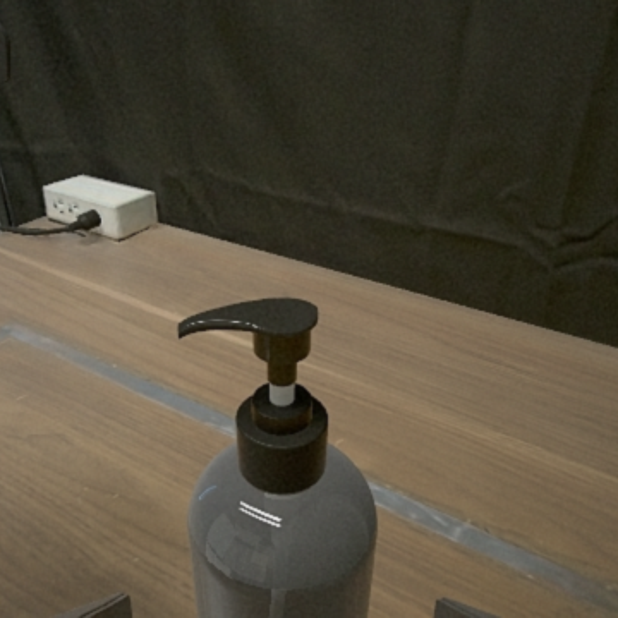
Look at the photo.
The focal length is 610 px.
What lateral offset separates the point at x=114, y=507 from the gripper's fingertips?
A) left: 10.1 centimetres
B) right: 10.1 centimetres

A) left: 10.1 centimetres

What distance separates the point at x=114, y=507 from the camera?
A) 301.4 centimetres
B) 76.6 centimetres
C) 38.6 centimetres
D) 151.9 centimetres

C) 38.6 centimetres

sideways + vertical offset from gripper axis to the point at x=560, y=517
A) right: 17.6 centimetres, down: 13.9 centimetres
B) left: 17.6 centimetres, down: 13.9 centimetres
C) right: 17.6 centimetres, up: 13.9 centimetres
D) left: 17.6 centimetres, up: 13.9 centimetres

A) right: 17.6 centimetres, down: 13.9 centimetres

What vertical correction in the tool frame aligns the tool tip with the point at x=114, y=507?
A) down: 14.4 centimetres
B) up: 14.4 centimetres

A) down: 14.4 centimetres

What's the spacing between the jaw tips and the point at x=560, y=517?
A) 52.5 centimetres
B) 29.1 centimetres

B) 29.1 centimetres

